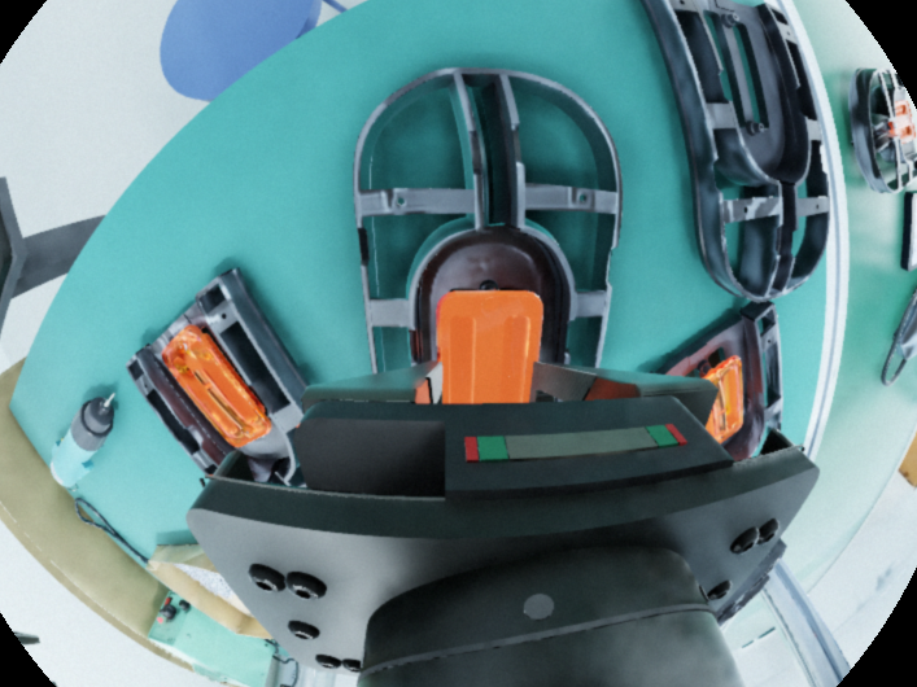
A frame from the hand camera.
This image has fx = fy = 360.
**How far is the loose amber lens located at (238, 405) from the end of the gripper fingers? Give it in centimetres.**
12.9

